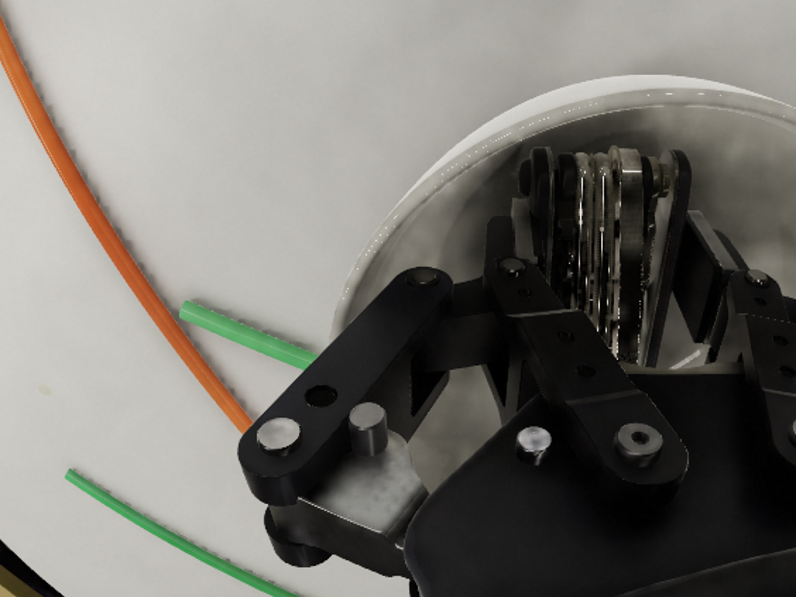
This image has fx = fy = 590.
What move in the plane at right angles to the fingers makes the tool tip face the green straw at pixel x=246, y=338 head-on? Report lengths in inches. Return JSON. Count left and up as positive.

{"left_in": 5.1, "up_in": -2.3}

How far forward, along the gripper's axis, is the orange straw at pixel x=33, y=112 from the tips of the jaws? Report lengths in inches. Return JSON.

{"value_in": 0.9}

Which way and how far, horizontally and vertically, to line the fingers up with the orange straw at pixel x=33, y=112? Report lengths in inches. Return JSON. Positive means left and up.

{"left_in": 8.3, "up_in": 1.5}

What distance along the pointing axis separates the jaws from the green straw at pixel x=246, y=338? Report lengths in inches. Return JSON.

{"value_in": 0.9}

